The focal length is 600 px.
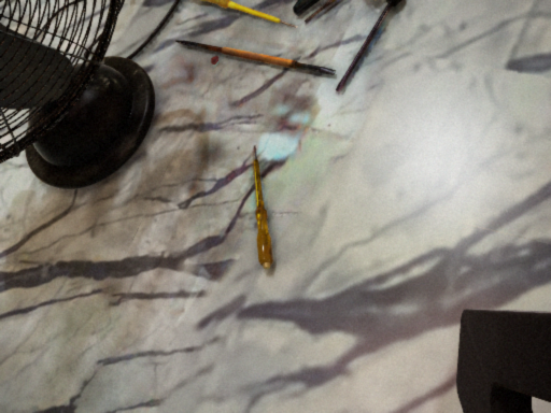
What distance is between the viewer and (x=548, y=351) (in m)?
0.07

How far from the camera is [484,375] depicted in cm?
8.5

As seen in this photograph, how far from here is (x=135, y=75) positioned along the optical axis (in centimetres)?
91.4

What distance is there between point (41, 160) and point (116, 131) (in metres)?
0.14

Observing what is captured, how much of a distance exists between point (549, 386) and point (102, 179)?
85.2cm

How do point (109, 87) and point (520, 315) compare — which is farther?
point (109, 87)

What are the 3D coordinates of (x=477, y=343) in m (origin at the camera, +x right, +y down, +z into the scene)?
(0.030, 0.020, 0.088)

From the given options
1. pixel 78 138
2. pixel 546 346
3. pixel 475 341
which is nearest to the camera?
pixel 546 346

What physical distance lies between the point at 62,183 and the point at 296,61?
38.2cm

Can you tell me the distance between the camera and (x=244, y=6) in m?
0.90

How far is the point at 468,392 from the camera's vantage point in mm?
92

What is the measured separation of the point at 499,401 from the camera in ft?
0.27

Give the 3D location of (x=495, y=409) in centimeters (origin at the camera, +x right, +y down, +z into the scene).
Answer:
(3.0, 2.8, 8.3)

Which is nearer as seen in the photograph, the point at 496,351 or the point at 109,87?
the point at 496,351

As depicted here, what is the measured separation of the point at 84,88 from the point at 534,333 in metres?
0.78

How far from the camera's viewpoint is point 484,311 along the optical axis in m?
0.09

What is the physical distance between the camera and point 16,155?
2.520ft
